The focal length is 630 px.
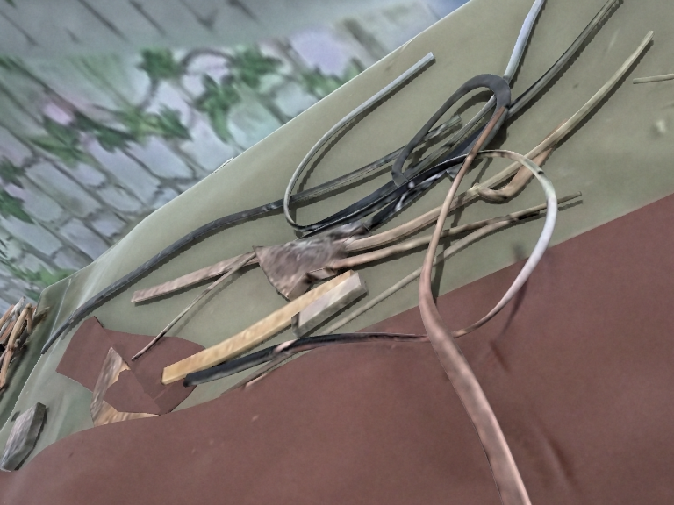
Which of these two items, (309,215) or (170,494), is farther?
(309,215)

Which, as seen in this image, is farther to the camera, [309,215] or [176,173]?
[176,173]

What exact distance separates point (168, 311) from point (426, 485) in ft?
0.692

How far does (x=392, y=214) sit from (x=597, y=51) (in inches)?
3.44

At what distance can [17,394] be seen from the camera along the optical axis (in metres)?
0.435

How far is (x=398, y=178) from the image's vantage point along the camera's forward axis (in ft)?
0.764

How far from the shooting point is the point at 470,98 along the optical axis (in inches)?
9.68

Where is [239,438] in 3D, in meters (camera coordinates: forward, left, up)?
(0.210, 0.033, -0.062)

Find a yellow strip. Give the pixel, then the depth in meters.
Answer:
(263, 325), 0.242 meters

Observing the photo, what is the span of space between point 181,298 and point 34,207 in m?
0.310

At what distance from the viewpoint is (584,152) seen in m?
0.181

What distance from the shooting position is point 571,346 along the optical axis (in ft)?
0.455

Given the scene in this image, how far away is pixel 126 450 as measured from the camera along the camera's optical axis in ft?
0.819

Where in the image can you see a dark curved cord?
[391, 185]

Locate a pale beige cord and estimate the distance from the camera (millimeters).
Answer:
(555, 135), 189 millimeters

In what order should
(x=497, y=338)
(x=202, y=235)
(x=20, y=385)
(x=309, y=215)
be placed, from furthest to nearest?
1. (x=20, y=385)
2. (x=202, y=235)
3. (x=309, y=215)
4. (x=497, y=338)

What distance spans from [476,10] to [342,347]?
0.580 ft

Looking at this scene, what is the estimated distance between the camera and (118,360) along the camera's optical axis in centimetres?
31.4

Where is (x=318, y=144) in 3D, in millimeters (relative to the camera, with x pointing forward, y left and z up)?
(294, 9, 51)

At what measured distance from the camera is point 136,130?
461 mm

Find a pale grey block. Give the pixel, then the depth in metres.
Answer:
(338, 295), 0.215 metres

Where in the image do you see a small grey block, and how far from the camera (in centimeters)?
[23, 443], 33.5 centimeters

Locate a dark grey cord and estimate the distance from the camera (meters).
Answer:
(183, 242), 0.334 meters
